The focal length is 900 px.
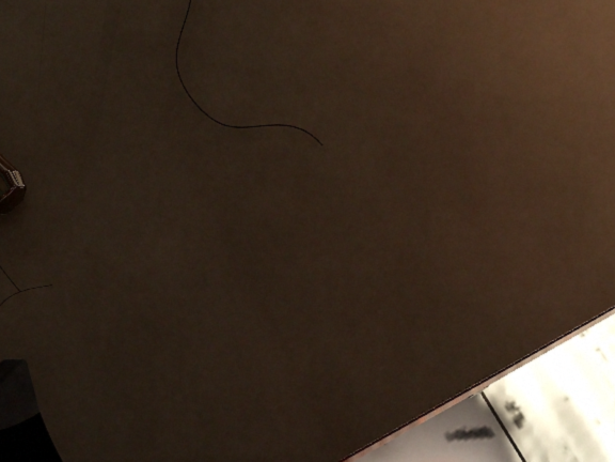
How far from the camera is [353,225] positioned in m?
0.223

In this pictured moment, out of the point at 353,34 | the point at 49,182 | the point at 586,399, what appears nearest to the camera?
the point at 49,182

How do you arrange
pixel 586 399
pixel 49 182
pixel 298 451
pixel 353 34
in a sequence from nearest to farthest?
pixel 298 451
pixel 49 182
pixel 353 34
pixel 586 399

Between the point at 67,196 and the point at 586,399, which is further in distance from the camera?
the point at 586,399

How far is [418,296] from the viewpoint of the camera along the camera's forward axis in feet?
0.711

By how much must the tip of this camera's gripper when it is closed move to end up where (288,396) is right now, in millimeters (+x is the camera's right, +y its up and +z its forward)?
(-7, -15, 76)

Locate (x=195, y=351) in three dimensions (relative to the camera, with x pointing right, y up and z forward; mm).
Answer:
(-26, -28, 208)

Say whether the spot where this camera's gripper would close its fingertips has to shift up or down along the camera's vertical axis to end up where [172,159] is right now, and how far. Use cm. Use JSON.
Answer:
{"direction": "up", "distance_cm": 4.1}

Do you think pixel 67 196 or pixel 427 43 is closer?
pixel 67 196

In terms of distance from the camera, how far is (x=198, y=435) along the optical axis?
20.1cm

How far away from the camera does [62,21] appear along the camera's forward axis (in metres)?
0.239

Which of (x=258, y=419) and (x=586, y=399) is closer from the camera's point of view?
(x=258, y=419)

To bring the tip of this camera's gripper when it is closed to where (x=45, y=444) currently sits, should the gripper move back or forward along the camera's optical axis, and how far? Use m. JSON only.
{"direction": "back", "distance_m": 0.112}

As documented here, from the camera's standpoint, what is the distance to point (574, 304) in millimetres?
219

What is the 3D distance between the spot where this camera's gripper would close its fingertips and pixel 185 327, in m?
0.087

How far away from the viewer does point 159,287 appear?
21.4 centimetres

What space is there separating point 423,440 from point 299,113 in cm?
76.6

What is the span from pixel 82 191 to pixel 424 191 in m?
0.084

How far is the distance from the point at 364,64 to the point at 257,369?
87mm

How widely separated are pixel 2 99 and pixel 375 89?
0.095 m

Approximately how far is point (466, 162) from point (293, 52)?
0.054 meters

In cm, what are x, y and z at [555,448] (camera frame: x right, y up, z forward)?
(26.4, -23.1, 95.2)

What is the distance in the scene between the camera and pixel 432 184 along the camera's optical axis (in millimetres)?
228

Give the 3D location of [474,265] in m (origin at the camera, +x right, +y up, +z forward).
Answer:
(0.041, -0.009, 0.221)

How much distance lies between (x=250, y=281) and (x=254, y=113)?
0.045m

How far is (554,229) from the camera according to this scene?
0.226 meters

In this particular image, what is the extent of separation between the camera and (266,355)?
20.9 centimetres
